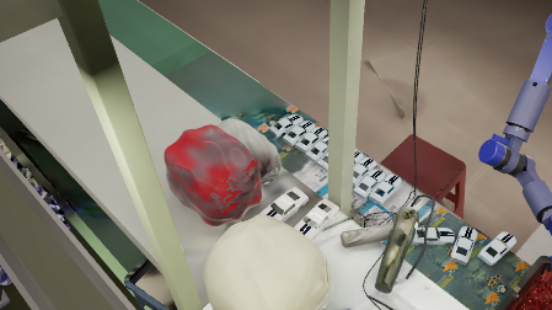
### How far away does the short grey cylinder at x=370, y=235 sit from the point where this was shot?
A: 2.2 m
B: 1.2 m
B: 1.2 m

### What depth does the camera see the surface at x=71, y=84 at?
A: 2.3 m
B: 1.6 m
B: 1.6 m

### What's the z-distance of the surface at x=441, y=276 from the camera?
A: 0.8 m
B: 1.5 m
B: 1.5 m

### So how far away from us is the surface at x=247, y=212 in this picture?
A: 1.3 m
B: 1.9 m
C: 2.7 m
A: 1.3 m

### distance from camera to the surface at x=75, y=22?
A: 0.6 m
B: 0.3 m
A: 0.6 m

### between the surface at x=500, y=210 and the surface at x=69, y=69 which is further from camera
A: the surface at x=500, y=210
B: the surface at x=69, y=69
A: the surface at x=500, y=210

### For this image, determine the depth of the surface at x=108, y=42.
A: 0.6 m
B: 0.1 m
C: 0.3 m
D: 1.2 m
A: 0.6 m

